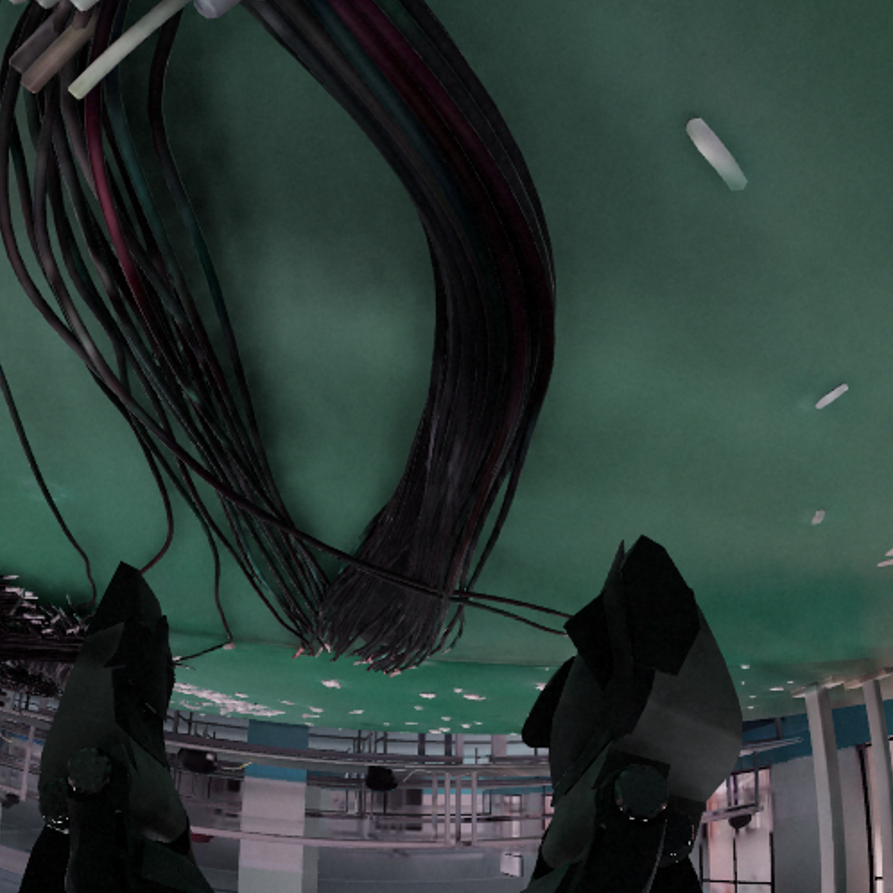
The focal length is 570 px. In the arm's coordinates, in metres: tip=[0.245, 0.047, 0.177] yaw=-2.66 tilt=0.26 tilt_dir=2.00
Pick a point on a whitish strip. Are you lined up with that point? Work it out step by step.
Whitish strip: at (736, 180)
Spot straight below the gripper: (384, 309)
Error right in the picture ≈ 0.092 m
Error up in the picture ≈ 0.056 m
Picture right, in the arm's axes = (cos(yaw), sin(yaw)) = (cos(-2.66), sin(-2.66)) = (-0.886, -0.463)
Picture up, in the arm's axes = (-sin(yaw), cos(yaw)) = (0.463, -0.886)
Move = error right × picture right + error up × picture up = 0.092 × (-0.886, -0.463) + 0.056 × (0.463, -0.886) = (-0.056, -0.092) m
New position = tip + move = (0.245, 0.047) + (-0.056, -0.092) = (0.189, -0.045) m
Length of the move = √((-0.056)² + (-0.092)²) = 0.108 m
Lined up (within 0.02 m)? 0.108 ≥ 0.02, so no
